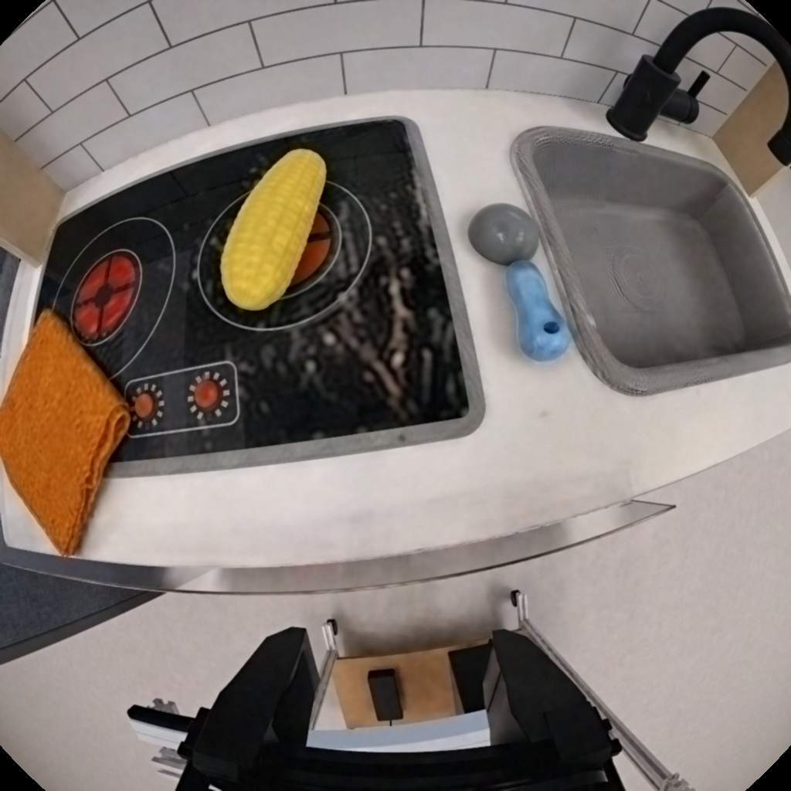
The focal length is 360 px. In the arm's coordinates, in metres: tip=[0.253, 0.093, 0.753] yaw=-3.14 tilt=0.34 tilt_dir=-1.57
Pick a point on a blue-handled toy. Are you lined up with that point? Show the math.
Blue-handled toy: pixel (541, 341)
Spot straight below the gripper: (395, 483)
Offset right in the image ≈ 0.057 m
Offset up in the image ≈ 0.105 m
Image right, in the arm's axes = (cos(yaw), sin(yaw)) = (cos(-3.14), sin(-3.14)) = (-1.000, -0.002)
Image up, in the arm's axes = (-sin(yaw), cos(yaw)) = (0.002, -1.000)
Move = offset right * image right + offset up * image up = 0.057 * (-1.000, -0.002) + 0.105 * (0.002, -1.000) = (-0.057, -0.105) m
Goal = tip + move = (0.253, 0.093) + (-0.057, -0.105) = (0.196, -0.012) m
Length of the move = sqrt((-0.057)^2 + (-0.105)^2) = 0.119 m
Lined up (within 0.02 m)? 0.119 >= 0.02, so no
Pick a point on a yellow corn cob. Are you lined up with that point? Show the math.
Yellow corn cob: pixel (273, 248)
Spot straight below the gripper: (395, 483)
Offset right in the image ≈ -0.047 m
Offset up in the image ≈ 0.134 m
Image right, in the arm's axes = (cos(yaw), sin(yaw)) = (cos(-3.14), sin(-3.14)) = (-1.000, -0.002)
Image up, in the arm's axes = (-sin(yaw), cos(yaw)) = (0.002, -1.000)
Move = offset right * image right + offset up * image up = -0.047 * (-1.000, -0.002) + 0.134 * (0.002, -1.000) = (0.047, -0.134) m
Goal = tip + move = (0.253, 0.093) + (0.047, -0.134) = (0.300, -0.041) m
Length of the move = sqrt(0.047^2 + (-0.134)^2) = 0.142 m
Lined up (within 0.02 m)? 0.142 >= 0.02, so no
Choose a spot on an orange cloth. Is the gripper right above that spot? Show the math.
Orange cloth: pixel (60, 384)
Spot straight below the gripper: (395, 483)
Offset right in the image ≈ -0.180 m
Offset up in the image ≈ 0.088 m
Image right, in the arm's axes = (cos(yaw), sin(yaw)) = (cos(-3.14), sin(-3.14)) = (-1.000, -0.002)
Image up, in the arm's axes = (-sin(yaw), cos(yaw)) = (0.002, -1.000)
Move = offset right * image right + offset up * image up = -0.180 * (-1.000, -0.002) + 0.088 * (0.002, -1.000) = (0.180, -0.088) m
Goal = tip + move = (0.253, 0.093) + (0.180, -0.088) = (0.433, 0.005) m
Length of the move = sqrt(0.180^2 + (-0.088)^2) = 0.200 m
Lined up (within 0.02 m)? 0.200 >= 0.02, so no
